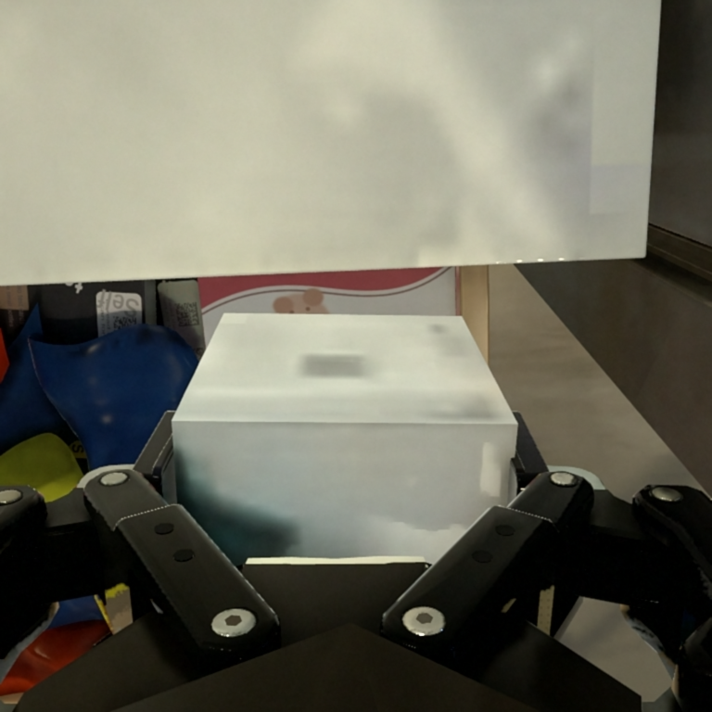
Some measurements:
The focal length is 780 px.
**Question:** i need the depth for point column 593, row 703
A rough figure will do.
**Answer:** The depth is 0.10m.

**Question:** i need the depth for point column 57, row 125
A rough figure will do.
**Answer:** The depth is 0.27m.

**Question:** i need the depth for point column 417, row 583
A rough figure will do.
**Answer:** The depth is 0.11m.

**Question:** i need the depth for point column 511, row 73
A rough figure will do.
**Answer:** The depth is 0.26m.

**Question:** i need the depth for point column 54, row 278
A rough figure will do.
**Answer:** The depth is 0.29m.

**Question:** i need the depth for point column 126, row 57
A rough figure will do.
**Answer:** The depth is 0.26m.

